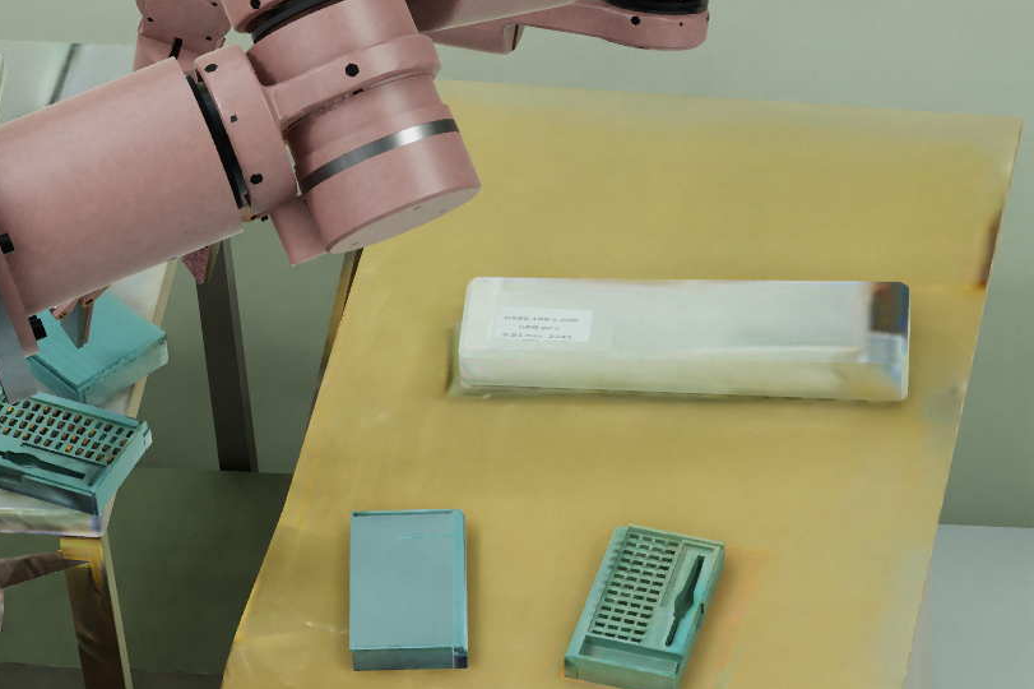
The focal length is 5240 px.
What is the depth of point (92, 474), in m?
3.11
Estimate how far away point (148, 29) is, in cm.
290.8
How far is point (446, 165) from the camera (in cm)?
256.2
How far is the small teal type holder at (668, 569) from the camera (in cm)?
323.5
